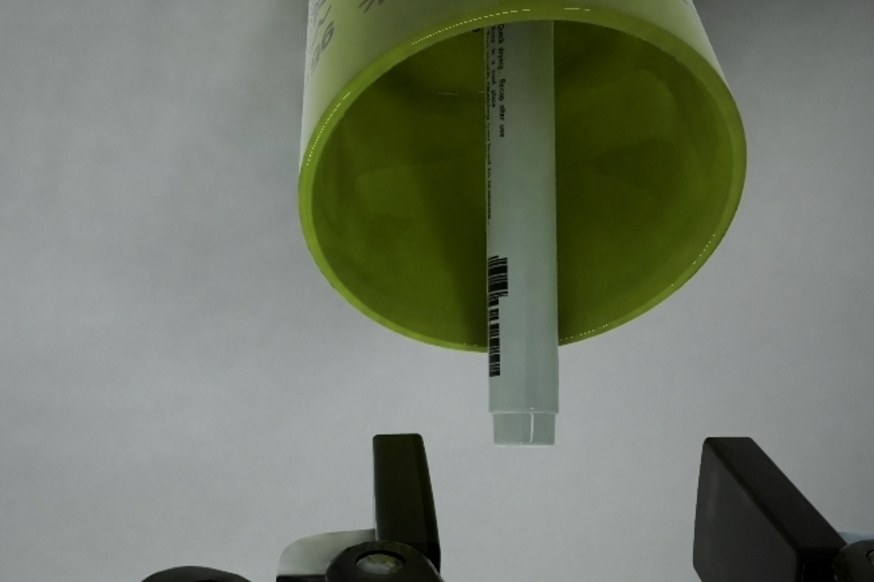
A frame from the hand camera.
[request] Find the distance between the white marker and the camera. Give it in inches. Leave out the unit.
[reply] 9.3
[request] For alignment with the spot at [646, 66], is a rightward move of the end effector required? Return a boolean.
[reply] true
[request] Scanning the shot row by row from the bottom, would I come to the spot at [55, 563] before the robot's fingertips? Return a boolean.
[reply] true
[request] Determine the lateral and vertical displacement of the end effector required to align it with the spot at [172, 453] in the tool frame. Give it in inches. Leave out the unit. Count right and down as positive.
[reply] (-3.8, 3.8)
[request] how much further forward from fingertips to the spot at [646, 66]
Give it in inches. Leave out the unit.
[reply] 4.8
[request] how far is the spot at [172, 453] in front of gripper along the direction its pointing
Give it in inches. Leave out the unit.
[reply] 9.5
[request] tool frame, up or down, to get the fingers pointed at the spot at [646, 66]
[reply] up
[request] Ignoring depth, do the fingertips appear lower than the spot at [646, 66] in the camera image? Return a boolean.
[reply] true
